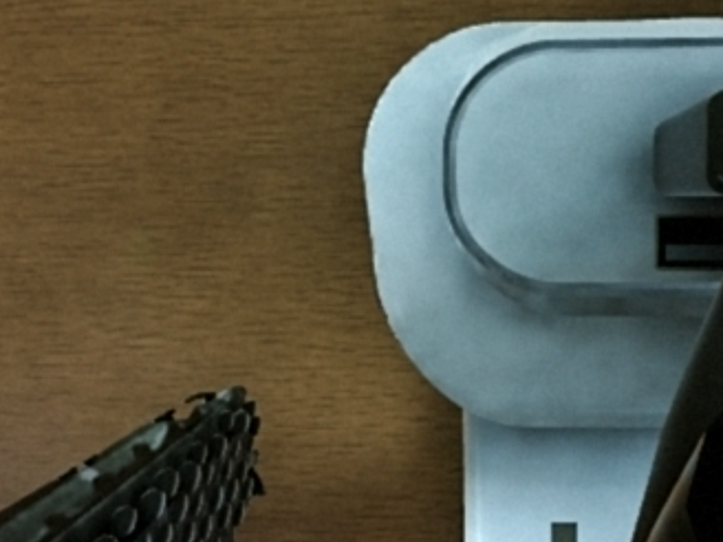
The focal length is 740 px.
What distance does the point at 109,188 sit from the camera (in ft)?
0.480

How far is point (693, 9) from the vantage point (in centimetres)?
12.0

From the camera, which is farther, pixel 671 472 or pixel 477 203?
pixel 477 203

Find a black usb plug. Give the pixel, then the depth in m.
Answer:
(717,135), 0.044 m

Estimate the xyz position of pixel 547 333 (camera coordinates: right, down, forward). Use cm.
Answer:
(2.0, 0.7, 7.6)

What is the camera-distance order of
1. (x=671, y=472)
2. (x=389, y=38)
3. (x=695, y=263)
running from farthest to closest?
(x=389, y=38) → (x=695, y=263) → (x=671, y=472)

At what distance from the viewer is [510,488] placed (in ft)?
0.341

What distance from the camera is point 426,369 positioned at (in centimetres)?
8.1

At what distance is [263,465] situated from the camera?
14.3 centimetres

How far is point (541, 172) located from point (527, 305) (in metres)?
0.014

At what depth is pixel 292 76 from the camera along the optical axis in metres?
0.137

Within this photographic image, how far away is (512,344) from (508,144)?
0.021 meters

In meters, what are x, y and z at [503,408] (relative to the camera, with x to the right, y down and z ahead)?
(0.016, 0.015, 0.079)

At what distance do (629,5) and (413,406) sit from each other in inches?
3.20

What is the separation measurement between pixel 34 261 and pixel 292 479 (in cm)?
6.2

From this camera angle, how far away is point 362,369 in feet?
0.453

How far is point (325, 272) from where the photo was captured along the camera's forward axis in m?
0.138

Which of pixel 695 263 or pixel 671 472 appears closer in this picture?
pixel 671 472
